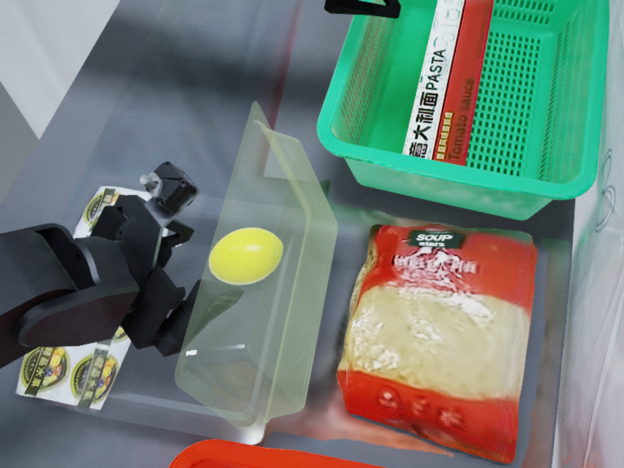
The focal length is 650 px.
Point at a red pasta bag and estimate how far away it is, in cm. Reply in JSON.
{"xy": [406, 361], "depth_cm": 57.2}
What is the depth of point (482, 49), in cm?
70.8
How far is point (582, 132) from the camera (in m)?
0.611
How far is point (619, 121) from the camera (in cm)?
58.0
